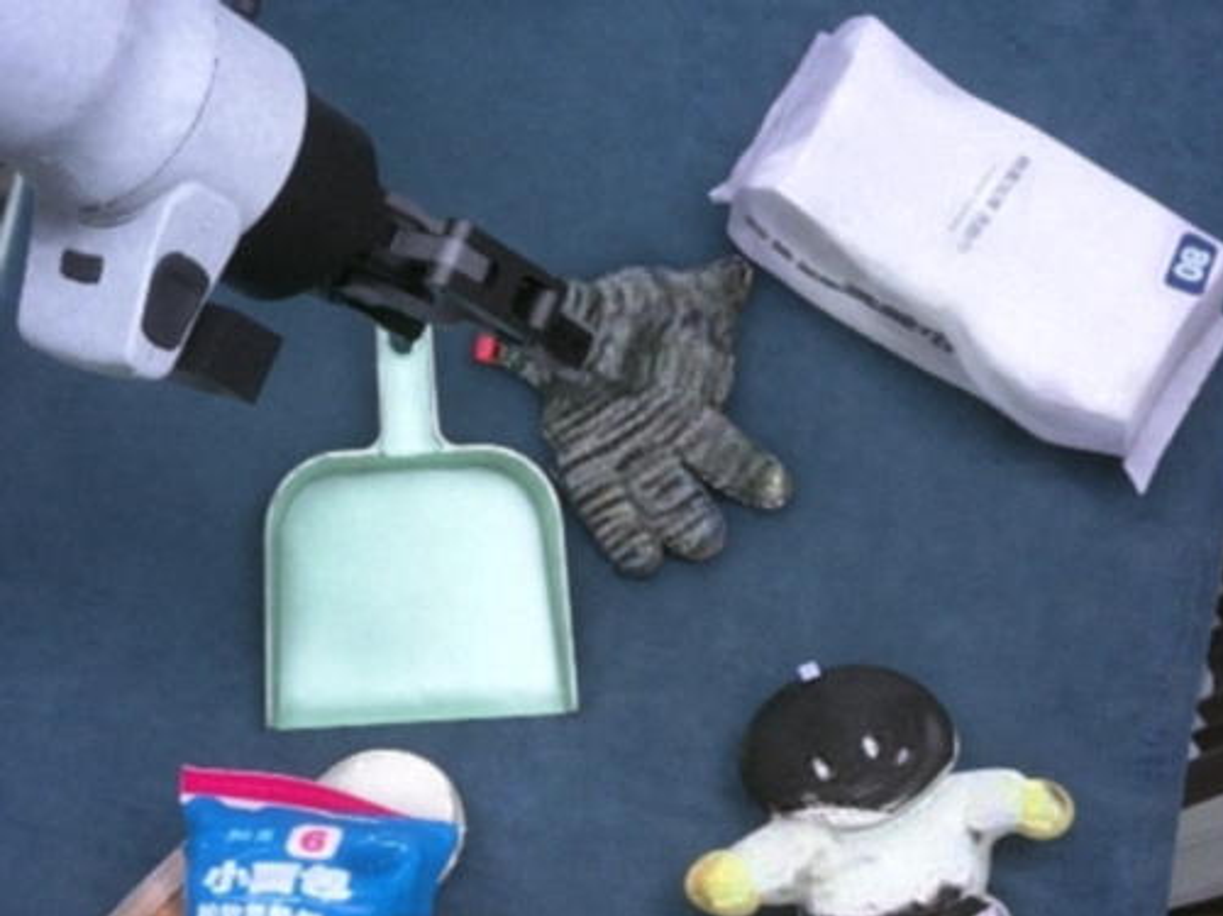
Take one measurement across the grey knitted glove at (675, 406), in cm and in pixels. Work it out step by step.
True size ~ 12.5 cm
Edge pixels: (590, 281), (739, 500)
Size in the image = sqrt((739 - 590)**2 + (500 - 281)**2) = 265 px
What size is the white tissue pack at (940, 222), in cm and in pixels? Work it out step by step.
True size ~ 23.9 cm
Edge pixels: (769, 111), (1198, 389)
Size in the image = sqrt((1198 - 769)**2 + (389 - 111)**2) = 511 px
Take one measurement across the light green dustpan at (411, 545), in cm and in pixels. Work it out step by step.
True size ~ 16.7 cm
Edge pixels: (401, 354), (422, 720)
Size in the image = sqrt((422 - 401)**2 + (720 - 354)**2) = 367 px
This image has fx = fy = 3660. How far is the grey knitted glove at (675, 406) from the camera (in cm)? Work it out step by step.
Distance from the camera = focal length * true size / size in the image = 3660 * 12.5 / 265 = 172.6 cm
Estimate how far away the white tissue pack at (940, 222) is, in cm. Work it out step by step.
Distance from the camera = focal length * true size / size in the image = 3660 * 23.9 / 511 = 171.2 cm
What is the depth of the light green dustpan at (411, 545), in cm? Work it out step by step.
Distance from the camera = focal length * true size / size in the image = 3660 * 16.7 / 367 = 166.5 cm
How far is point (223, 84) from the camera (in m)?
1.215
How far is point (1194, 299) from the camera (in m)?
1.672
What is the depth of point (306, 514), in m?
1.683
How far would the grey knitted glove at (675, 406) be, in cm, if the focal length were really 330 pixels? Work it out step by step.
Distance from the camera = focal length * true size / size in the image = 330 * 12.5 / 265 = 15.6 cm
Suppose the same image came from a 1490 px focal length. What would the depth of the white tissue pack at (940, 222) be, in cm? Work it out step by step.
Distance from the camera = focal length * true size / size in the image = 1490 * 23.9 / 511 = 69.7 cm
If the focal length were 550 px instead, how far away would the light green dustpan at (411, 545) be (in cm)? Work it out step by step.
Distance from the camera = focal length * true size / size in the image = 550 * 16.7 / 367 = 25.0 cm
